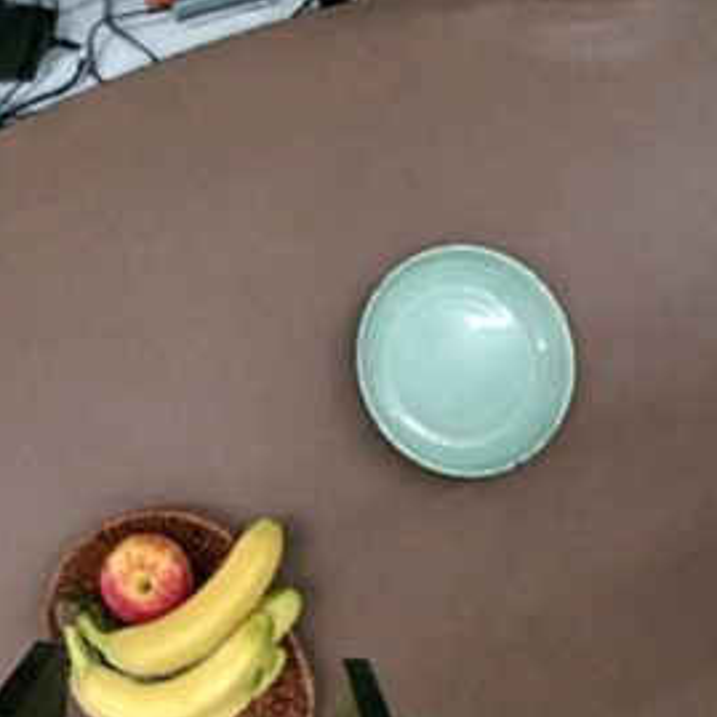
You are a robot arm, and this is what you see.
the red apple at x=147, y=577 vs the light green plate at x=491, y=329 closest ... the red apple
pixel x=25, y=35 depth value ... 54.9 centimeters
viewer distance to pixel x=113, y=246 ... 55.7 centimeters
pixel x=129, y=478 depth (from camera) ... 53.7 centimeters
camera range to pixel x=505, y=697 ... 56.3 centimeters
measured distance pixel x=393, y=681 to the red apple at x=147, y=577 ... 25.3 centimeters
